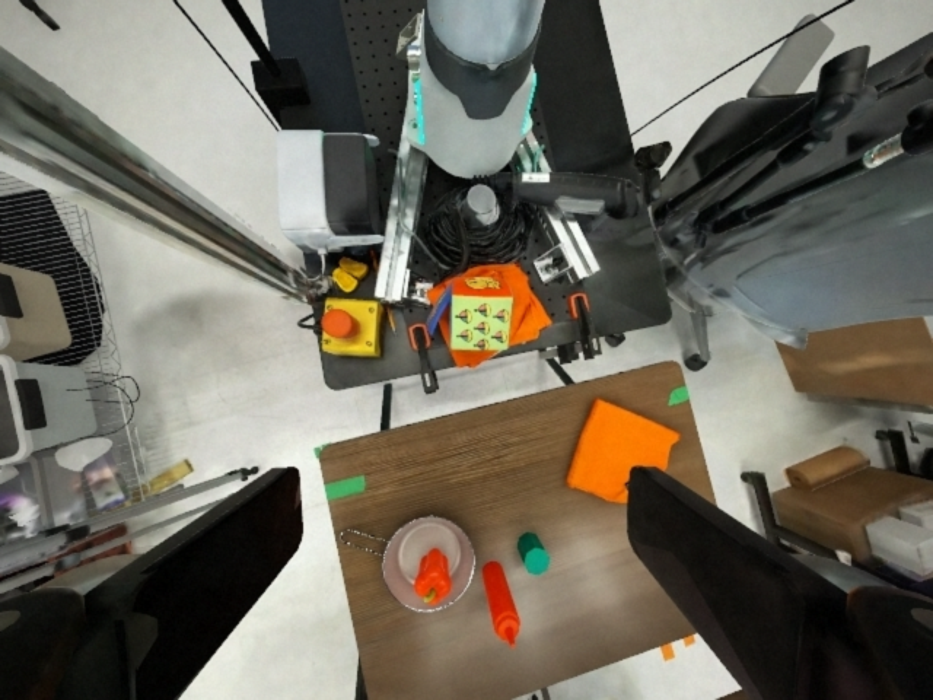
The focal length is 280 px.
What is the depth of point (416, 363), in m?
0.45
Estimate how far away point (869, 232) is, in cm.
42.2
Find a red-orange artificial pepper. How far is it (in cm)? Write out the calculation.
Position in the image: (430, 591)
Endpoints: (420, 563), (448, 592)
Span in pixels = sqrt((448 - 420)**2 + (592 - 563)**2) = 40 px
Real span ~ 5.5 cm
Depth = focal length * real span / span in pixels = 280 * 5.5 / 40 = 38.5 cm
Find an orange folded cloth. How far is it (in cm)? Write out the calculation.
Position in the image: (624, 438)
Endpoints: (604, 498), (638, 415)
Span in pixels = sqrt((638 - 604)**2 + (498 - 415)**2) = 90 px
Real span ~ 14.5 cm
Depth = focal length * real span / span in pixels = 280 * 14.5 / 90 = 45.1 cm
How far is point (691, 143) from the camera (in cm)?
56.6
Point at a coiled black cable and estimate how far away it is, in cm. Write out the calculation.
Position in the image: (467, 251)
Endpoints: (442, 196), (501, 265)
Span in pixels = sqrt((501 - 442)**2 + (265 - 196)**2) = 91 px
Real span ~ 13.9 cm
Depth = focal length * real span / span in pixels = 280 * 13.9 / 91 = 42.8 cm
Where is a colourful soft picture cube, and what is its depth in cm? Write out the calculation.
Position in the image: (473, 331)
Endpoints: (430, 313), (511, 313)
Span in pixels = 511 - 430 = 81 px
Real span ~ 11.2 cm
Depth = focal length * real span / span in pixels = 280 * 11.2 / 81 = 38.7 cm
